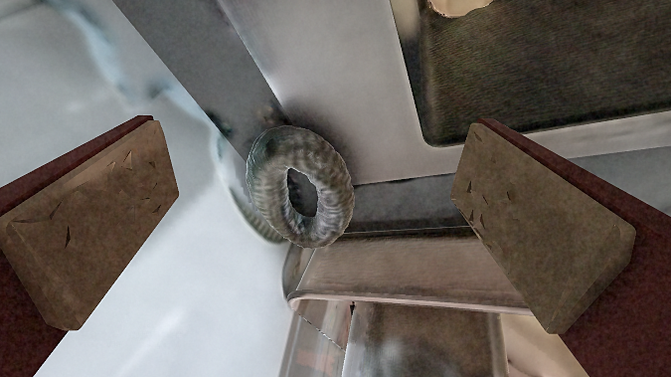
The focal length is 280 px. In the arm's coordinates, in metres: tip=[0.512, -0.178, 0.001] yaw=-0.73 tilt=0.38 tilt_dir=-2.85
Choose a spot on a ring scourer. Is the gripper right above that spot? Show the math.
Ring scourer: at (269, 158)
Spot straight below the gripper: (352, 34)
Error right in the picture ≈ -0.039 m
Error up in the picture ≈ -0.063 m
Picture right, in the arm's axes = (cos(yaw), sin(yaw)) = (cos(-0.73), sin(-0.73)) = (0.745, -0.667)
Picture up, in the arm's axes = (-sin(yaw), cos(yaw)) = (0.667, 0.745)
Move = error right × picture right + error up × picture up = -0.039 × (0.745, -0.667) + (-0.063) × (0.667, 0.745) = (-0.071, -0.021) m
New position = tip + move = (0.512, -0.178) + (-0.071, -0.021) = (0.441, -0.199) m
Length of the move = √((-0.071)² + (-0.021)²) = 0.074 m
Lined up (within 0.02 m)? 0.074 ≥ 0.02, so no
